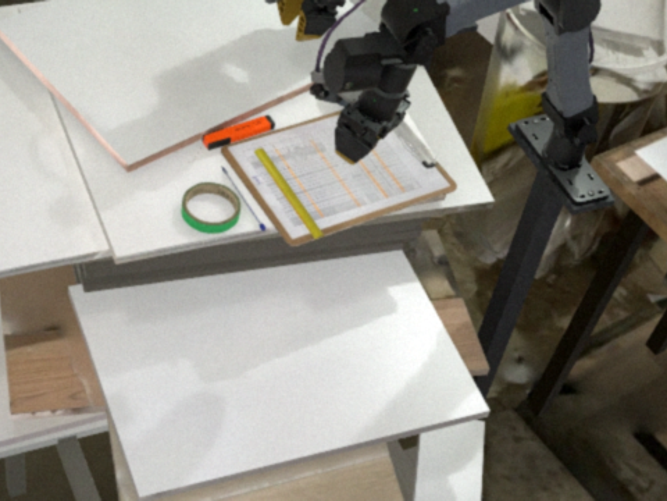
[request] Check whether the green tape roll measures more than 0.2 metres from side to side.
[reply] no
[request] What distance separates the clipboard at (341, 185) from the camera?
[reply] about 2.08 metres
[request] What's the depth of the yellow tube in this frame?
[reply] about 2.08 metres
